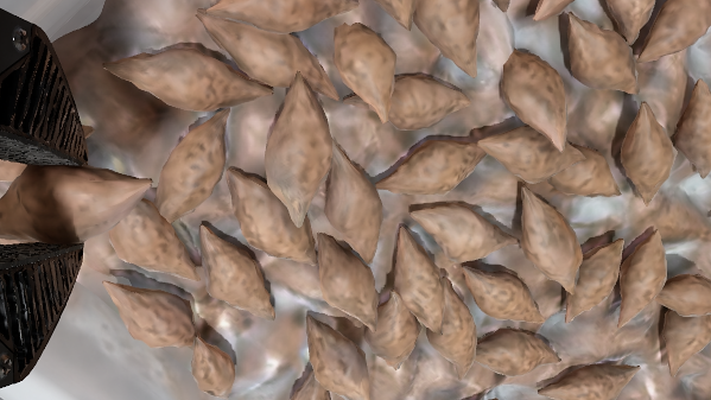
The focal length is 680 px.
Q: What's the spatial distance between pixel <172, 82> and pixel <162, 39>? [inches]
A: About 0.9 inches apart.
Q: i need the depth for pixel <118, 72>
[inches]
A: Somewhere near 9.9 inches.
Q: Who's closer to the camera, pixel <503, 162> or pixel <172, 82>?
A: Closer: pixel <172, 82>
